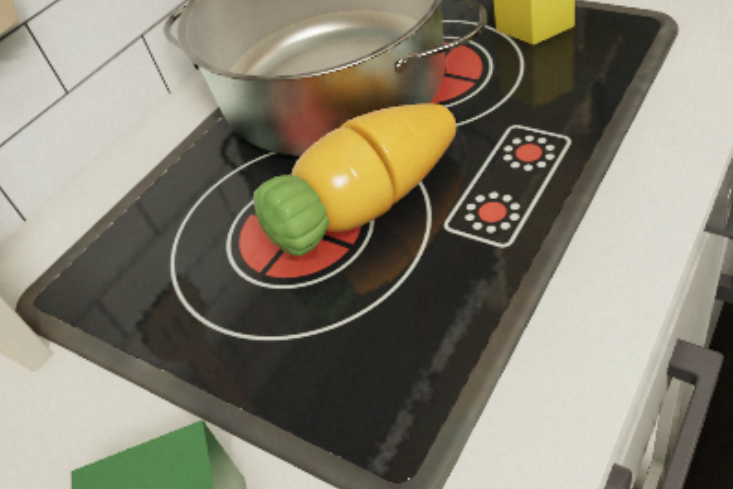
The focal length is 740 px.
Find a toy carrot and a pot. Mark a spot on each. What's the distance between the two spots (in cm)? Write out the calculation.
Toy carrot: pixel (414, 140), depth ≈ 28.7 cm
Pot: pixel (359, 4), depth ≈ 39.1 cm
Offset in the image plane ≈ 8.7 cm
Depth offset = 39.1 - 28.7 = 10.4 cm
Distance = √(offset in the image plane² + depth offset²) = √(8.7² + 10.4²) = 13.6 cm
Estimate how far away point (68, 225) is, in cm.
33.0
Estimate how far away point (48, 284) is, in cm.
30.2
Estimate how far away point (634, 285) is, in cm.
26.3
